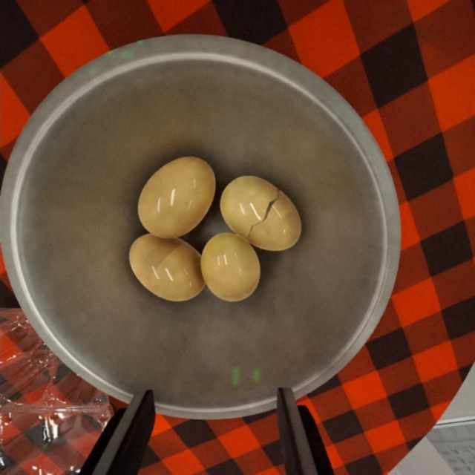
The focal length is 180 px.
Any idea how wide the egg @ [231, 255] is? Round it.
4 centimeters
How far off is the egg @ [231, 255] from whoever took this picture? Round it.
11 centimeters
